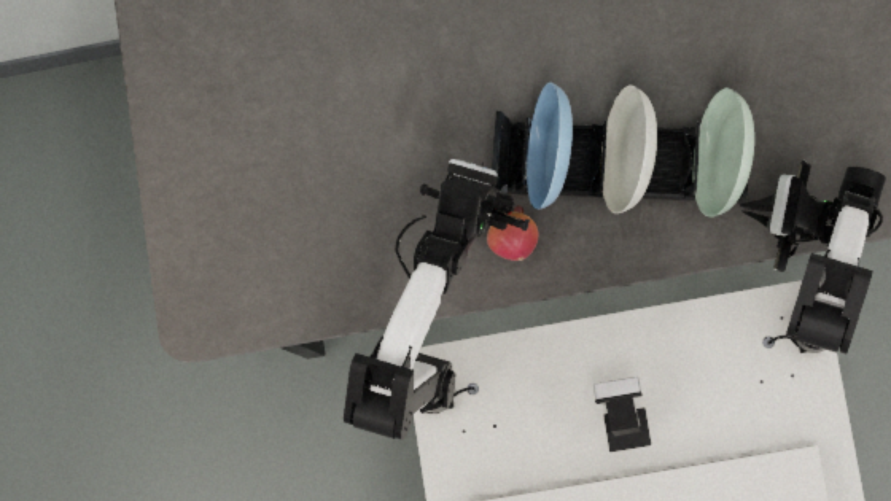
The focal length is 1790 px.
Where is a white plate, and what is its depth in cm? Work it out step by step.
Location: (624, 188)
Edges: (627, 209), (634, 86)
Size in pixels = √((634 - 627)² + (209 - 86)²) = 123 px
Physical size ≈ 19.7 cm
Distance = focal length · physical size / size in pixels = 1790 · 19.7 / 123 = 286.7 cm
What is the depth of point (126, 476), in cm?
364.6
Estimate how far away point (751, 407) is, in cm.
276.9
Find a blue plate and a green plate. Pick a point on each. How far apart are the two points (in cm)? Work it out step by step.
Blue plate: pixel (548, 153), depth ≈ 282.1 cm
Green plate: pixel (718, 175), depth ≈ 277.6 cm
Difference in the image plane ≈ 26.6 cm
Depth difference = 282.1 - 277.6 = 4.5 cm
Total distance = √(difference in the image plane² + depth difference²) = √(26.6² + 4.5²) = 27.0 cm
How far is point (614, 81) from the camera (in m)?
2.86
